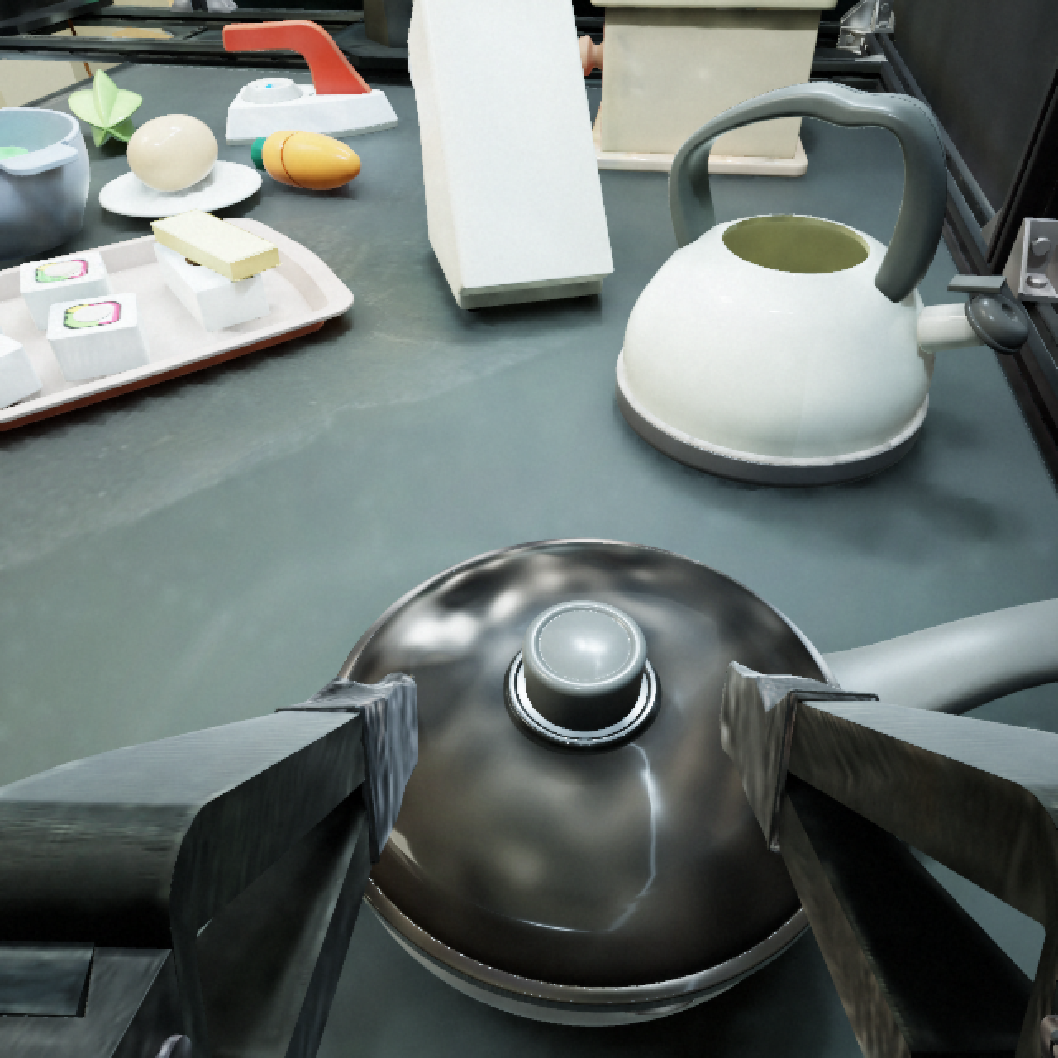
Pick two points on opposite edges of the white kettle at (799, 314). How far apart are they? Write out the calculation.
Physical size ~ 14.0 cm
Edges: (711, 119), (872, 475)
Apparent size = sqrt((872 - 711)**2 + (475 - 119)**2) = 391 px
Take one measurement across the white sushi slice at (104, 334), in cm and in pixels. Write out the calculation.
Physical size ~ 4.2 cm
Edges: (49, 344), (146, 328)
Apparent size = sqrt((146 - 49)**2 + (344 - 328)**2) = 98 px
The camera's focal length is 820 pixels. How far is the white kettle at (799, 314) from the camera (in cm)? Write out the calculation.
Distance = focal length * physical size / apparent size = 820 * 14.0 / 391 = 29.4 cm
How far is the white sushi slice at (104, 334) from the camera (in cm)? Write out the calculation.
Distance = focal length * physical size / apparent size = 820 * 4.2 / 98 = 35.1 cm
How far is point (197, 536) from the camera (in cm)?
29.2
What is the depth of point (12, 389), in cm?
35.0
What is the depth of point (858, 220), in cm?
50.4
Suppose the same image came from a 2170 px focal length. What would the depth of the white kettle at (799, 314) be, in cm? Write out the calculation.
Distance = focal length * physical size / apparent size = 2170 * 14.0 / 391 = 77.7 cm
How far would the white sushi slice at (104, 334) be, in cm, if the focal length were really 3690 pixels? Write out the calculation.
Distance = focal length * physical size / apparent size = 3690 * 4.2 / 98 = 158.1 cm
